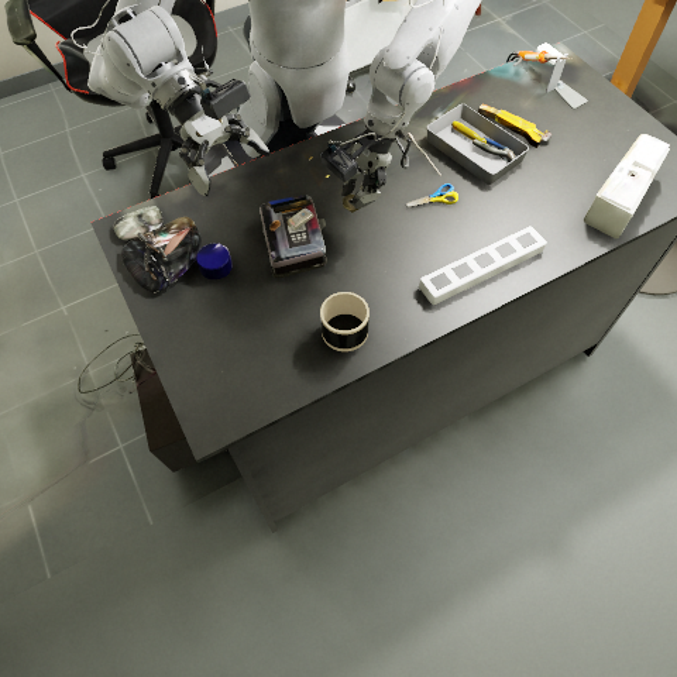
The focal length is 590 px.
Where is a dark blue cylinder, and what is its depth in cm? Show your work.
Position in the image: (210, 260)
Edge pixels: (196, 261), (232, 261)
Size in pixels = 232 − 196 = 36 px
Actual size ≈ 7.2 cm
Depth = focal length × actual size / size in pixels = 590 × 7.2 / 36 = 118.0 cm
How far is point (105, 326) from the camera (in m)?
2.079
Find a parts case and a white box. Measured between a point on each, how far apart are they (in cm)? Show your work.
Parts case: at (305, 241), depth ≈ 118.6 cm
White box: at (649, 160), depth ≈ 124.2 cm
Gap in the image plane ≈ 74.9 cm
Depth gap = 124.2 − 118.6 = 5.6 cm
Total distance = √(gap in the image plane² + depth gap²) = √(74.9² + 5.6²) = 75.1 cm
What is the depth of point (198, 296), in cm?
118.2
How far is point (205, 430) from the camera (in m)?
1.037
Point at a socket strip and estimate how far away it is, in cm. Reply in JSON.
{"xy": [460, 271], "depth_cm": 117.0}
